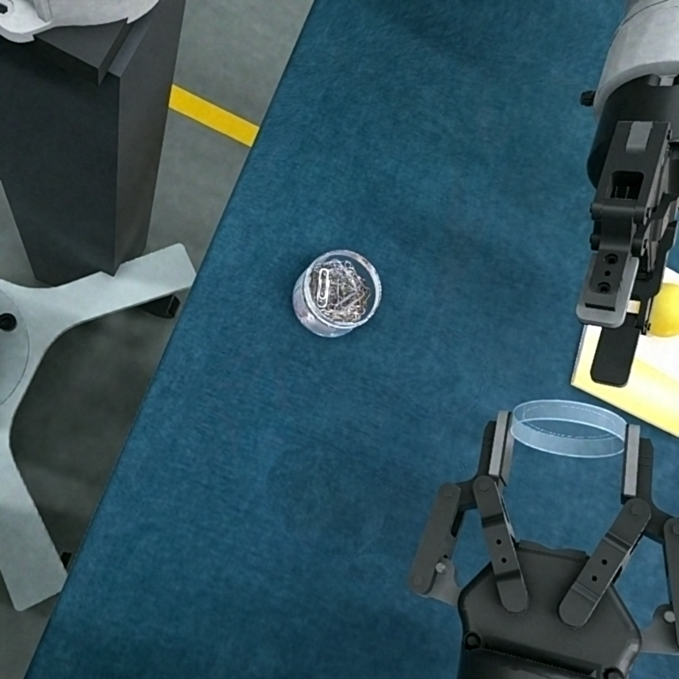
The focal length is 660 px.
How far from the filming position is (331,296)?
0.48 metres

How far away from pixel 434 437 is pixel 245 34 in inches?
45.47

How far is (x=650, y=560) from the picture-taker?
1.833ft

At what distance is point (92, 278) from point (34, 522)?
34.6 centimetres

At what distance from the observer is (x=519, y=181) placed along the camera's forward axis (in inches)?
23.45

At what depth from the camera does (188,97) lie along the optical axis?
130.7cm

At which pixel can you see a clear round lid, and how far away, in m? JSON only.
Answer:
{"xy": [553, 434], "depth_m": 0.379}

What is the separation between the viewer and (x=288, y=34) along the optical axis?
1.41 m

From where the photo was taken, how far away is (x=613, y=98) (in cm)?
39.4

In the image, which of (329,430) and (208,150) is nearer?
(329,430)

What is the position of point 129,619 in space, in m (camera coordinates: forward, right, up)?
(0.420, -0.134, -0.179)

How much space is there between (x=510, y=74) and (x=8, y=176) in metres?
0.56

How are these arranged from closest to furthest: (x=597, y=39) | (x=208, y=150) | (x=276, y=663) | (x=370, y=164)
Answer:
(x=276, y=663), (x=370, y=164), (x=597, y=39), (x=208, y=150)

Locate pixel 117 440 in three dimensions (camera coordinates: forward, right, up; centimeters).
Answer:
(113.4, -38.4, -17.5)

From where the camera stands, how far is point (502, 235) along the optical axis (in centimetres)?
57.7

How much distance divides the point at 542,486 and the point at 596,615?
242 mm

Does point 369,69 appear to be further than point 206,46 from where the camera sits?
No

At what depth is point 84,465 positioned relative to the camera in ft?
3.64
